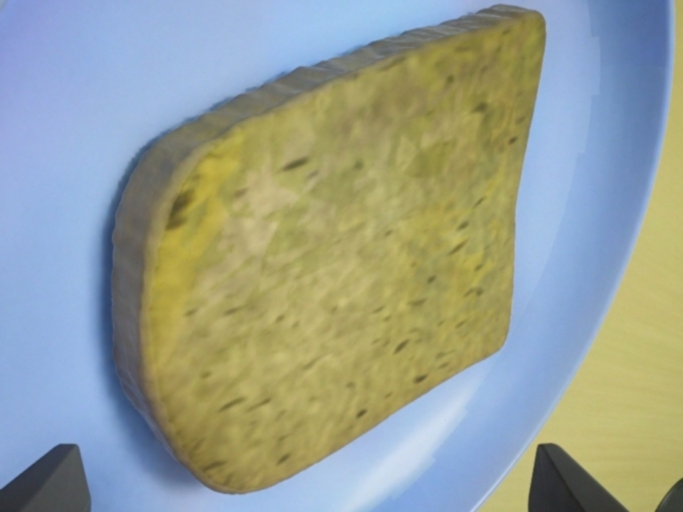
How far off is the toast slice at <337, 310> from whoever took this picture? The camera is 0.190 m from the toast slice at <337, 310>.
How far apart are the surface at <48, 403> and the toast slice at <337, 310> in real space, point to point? 0.066 m
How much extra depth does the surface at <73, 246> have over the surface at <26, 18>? Depth difference is 0.030 m.
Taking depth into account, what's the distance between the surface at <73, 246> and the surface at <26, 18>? Straight line: 0.046 m.
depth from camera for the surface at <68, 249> Estimated at 0.153 m.
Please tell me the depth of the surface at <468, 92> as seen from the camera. Around 0.189 m.
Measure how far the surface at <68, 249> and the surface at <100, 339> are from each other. They're about 0.023 m apart.
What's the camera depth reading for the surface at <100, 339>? That's 0.166 m.
